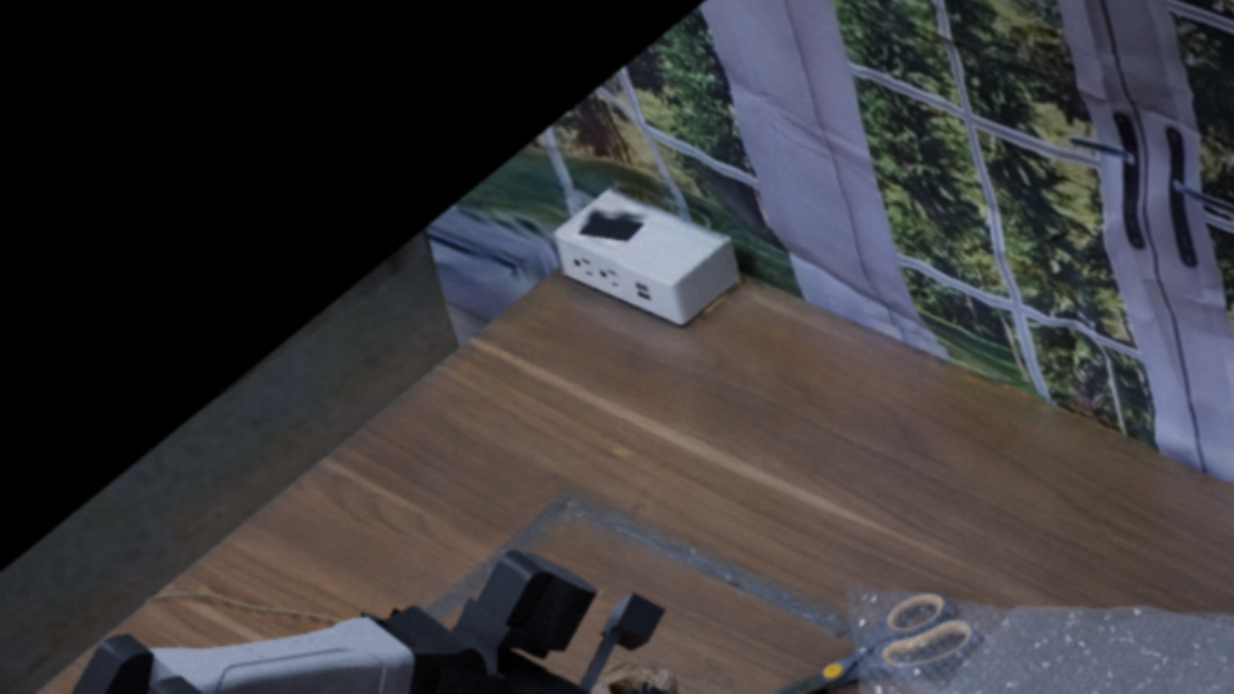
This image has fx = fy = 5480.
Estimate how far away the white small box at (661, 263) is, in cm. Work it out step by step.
Physical size: about 14.9 cm
Edges: (566, 222), (725, 291)
Size in the image = sqrt((725 - 566)^2 + (291 - 222)^2) = 173 px
Depth = focal length * physical size / size in the image = 5480 * 14.9 / 173 = 472.0 cm
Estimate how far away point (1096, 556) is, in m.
4.086
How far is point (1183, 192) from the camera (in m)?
3.894
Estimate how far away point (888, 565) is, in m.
4.129
